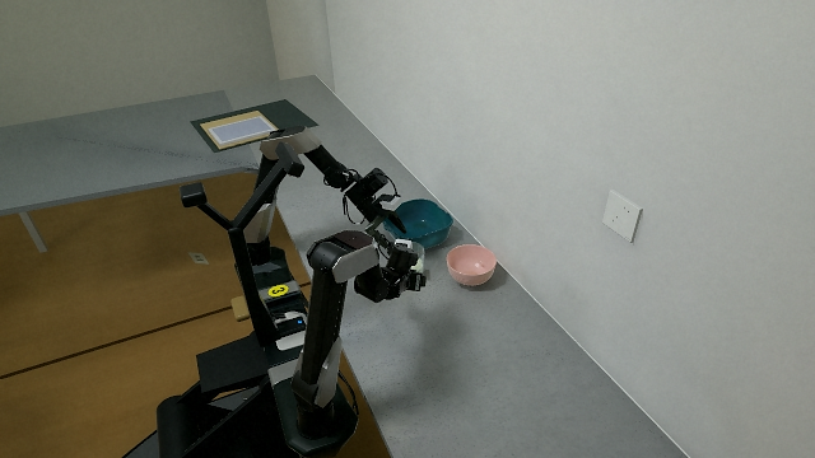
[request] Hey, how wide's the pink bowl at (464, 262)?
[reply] roughly 0.15 metres
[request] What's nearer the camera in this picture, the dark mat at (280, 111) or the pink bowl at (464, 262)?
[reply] the pink bowl
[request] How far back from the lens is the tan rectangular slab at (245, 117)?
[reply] roughly 2.61 metres
